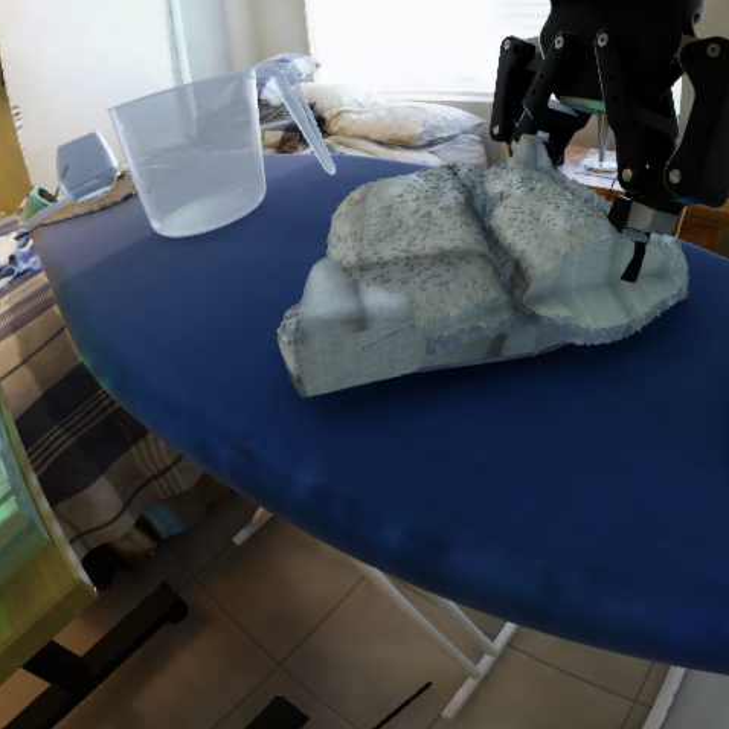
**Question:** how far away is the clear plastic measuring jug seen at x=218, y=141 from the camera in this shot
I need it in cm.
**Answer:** 29.6 centimeters

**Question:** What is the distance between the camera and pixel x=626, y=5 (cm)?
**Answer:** 11.6 centimeters

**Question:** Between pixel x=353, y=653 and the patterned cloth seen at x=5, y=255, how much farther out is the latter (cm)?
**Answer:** 15.0 centimeters

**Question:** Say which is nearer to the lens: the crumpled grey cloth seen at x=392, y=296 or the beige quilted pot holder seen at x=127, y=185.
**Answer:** The crumpled grey cloth

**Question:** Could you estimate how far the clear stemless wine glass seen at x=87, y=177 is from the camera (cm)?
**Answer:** 54.3 centimeters

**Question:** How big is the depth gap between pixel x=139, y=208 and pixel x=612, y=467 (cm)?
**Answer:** 35.3 centimeters

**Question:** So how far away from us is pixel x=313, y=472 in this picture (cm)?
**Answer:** 15.1 centimeters

